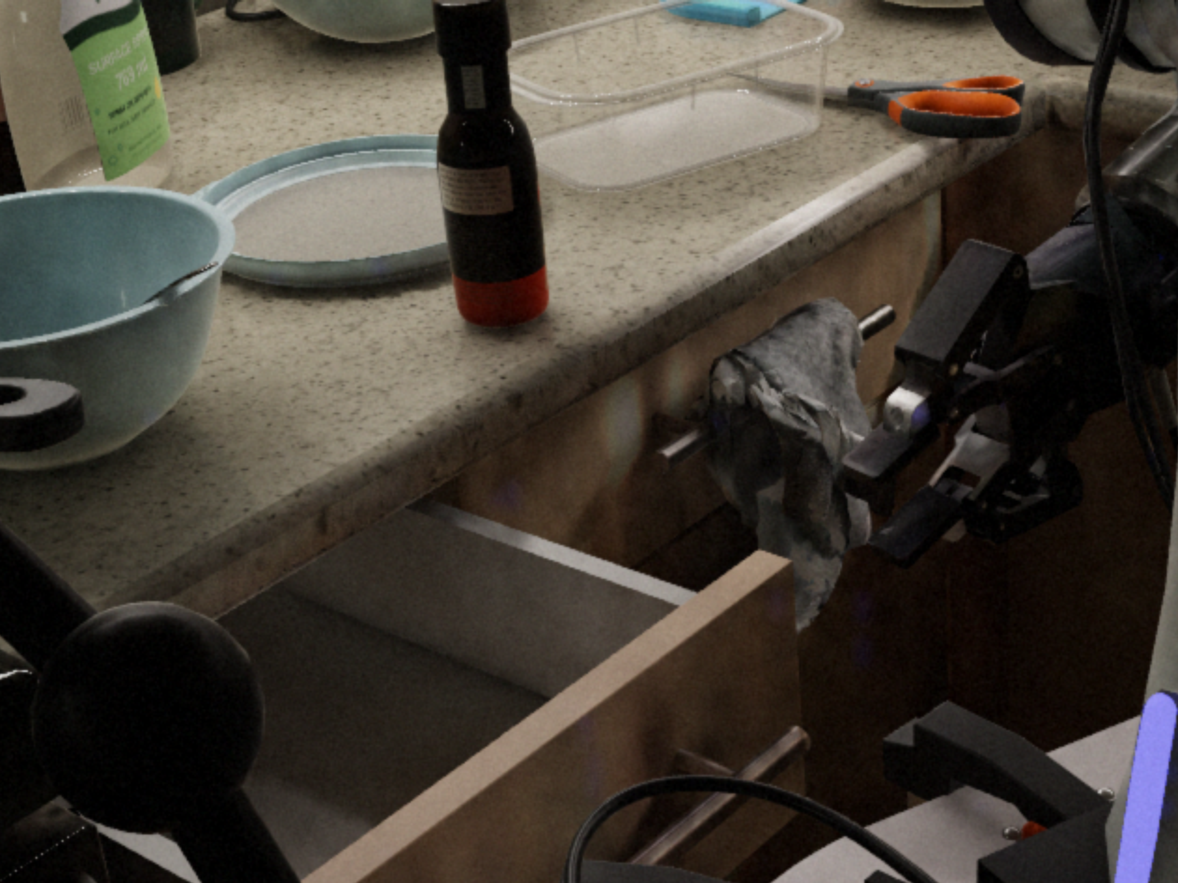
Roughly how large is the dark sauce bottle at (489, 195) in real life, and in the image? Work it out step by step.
Physical size: about 12.8 cm
Edge pixels: (474, 60), (504, 326)
Size in pixels = sqrt((504 - 474)^2 + (326 - 60)^2) = 268 px
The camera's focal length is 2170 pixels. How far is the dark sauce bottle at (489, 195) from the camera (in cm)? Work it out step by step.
Distance from the camera = focal length * physical size / size in pixels = 2170 * 12.8 / 268 = 103.6 cm
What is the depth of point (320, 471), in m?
0.928
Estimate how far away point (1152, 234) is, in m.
0.910
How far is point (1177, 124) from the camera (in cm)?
93.5
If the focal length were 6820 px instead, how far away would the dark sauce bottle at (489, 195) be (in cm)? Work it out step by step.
Distance from the camera = focal length * physical size / size in pixels = 6820 * 12.8 / 268 = 325.7 cm
